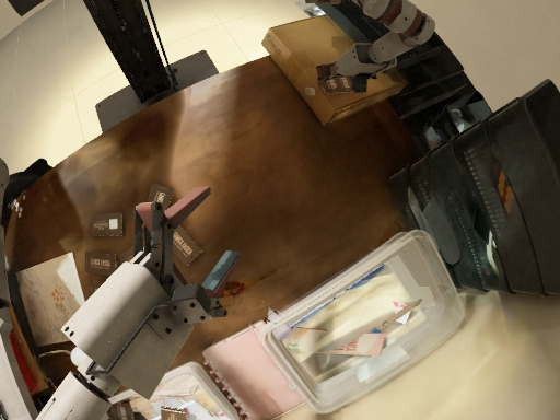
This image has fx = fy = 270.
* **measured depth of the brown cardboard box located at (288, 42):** 62 cm.
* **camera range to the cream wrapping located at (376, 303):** 47 cm.
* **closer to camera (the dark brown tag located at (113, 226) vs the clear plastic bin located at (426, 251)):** The clear plastic bin.
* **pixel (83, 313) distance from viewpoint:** 15 cm.
